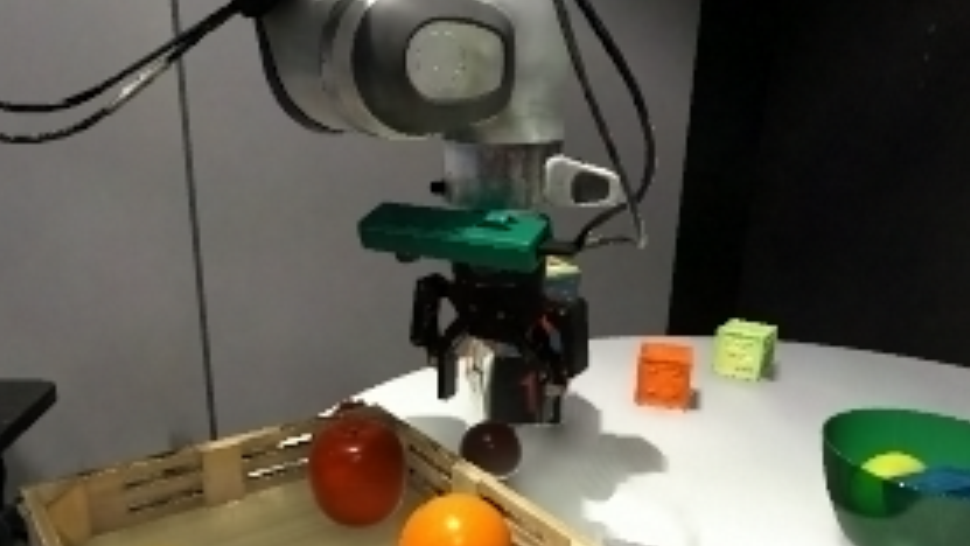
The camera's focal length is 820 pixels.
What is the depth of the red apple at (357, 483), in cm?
60.6
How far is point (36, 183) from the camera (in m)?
1.44
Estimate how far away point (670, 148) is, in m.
1.68
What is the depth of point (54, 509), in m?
0.55
